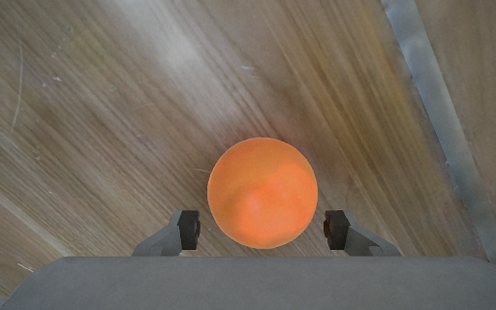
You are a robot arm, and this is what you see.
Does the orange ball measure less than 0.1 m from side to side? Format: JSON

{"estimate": true}

